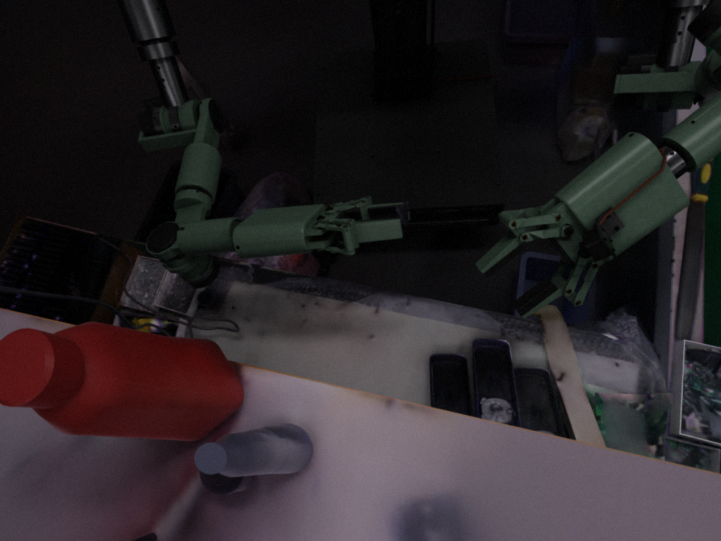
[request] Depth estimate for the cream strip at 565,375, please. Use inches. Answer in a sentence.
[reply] It's 27.8 inches away.
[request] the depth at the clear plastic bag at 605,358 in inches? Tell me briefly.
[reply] Close to 28.2 inches.
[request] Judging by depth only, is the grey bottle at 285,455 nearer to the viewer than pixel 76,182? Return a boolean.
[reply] true
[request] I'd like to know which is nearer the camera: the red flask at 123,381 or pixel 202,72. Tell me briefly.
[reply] The red flask at 123,381, it seems.
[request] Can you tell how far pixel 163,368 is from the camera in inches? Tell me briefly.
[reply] Maybe 8.7 inches.
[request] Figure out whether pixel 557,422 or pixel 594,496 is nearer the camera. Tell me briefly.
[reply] Pixel 594,496, by the look of it.
